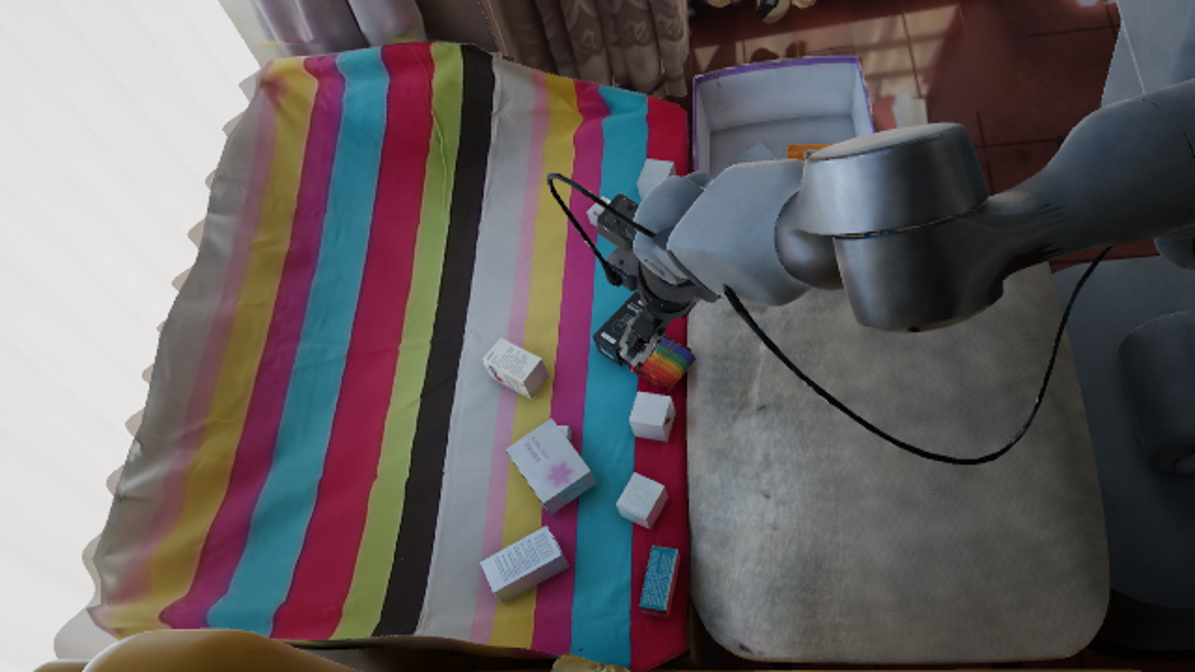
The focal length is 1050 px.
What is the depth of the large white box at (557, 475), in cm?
124.9
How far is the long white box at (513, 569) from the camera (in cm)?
115.9
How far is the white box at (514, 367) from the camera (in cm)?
130.0
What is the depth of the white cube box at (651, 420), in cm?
128.3
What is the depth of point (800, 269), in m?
0.700
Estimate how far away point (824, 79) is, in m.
1.543
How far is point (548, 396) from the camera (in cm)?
131.1
